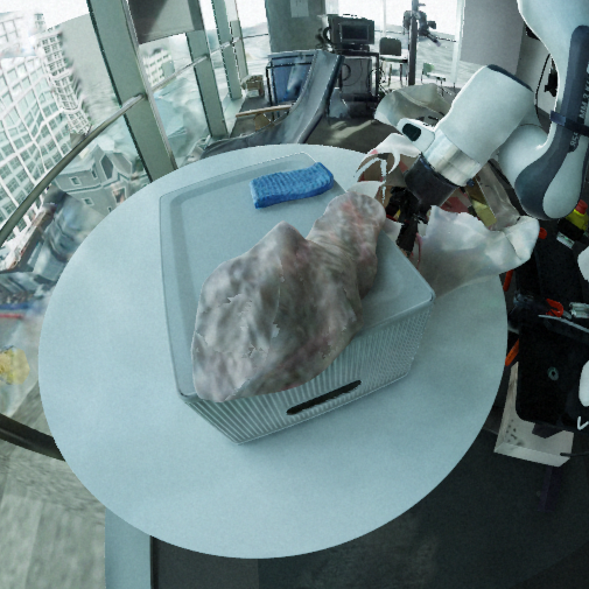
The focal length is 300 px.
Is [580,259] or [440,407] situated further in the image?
[580,259]

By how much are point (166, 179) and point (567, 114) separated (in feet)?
3.089

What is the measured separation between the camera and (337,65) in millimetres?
945

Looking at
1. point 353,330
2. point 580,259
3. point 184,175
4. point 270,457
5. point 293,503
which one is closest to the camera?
point 353,330

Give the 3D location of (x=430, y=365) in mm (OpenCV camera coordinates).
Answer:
(199, 104, 392)

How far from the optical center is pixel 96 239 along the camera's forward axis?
26.01 inches

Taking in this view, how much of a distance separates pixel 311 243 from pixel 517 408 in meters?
0.396

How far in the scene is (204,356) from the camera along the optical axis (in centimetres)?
21.4

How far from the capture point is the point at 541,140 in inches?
9.47

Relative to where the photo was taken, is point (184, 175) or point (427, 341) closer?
point (427, 341)

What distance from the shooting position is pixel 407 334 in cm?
29.7

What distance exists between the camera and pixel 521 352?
1.237 feet

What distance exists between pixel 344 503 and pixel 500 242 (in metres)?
0.367

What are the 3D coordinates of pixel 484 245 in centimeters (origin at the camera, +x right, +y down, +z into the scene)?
(23.1, -5.9, 30.5)

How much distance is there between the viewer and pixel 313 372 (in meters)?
0.235

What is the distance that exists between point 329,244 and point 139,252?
0.511 m

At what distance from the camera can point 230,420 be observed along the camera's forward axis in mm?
291
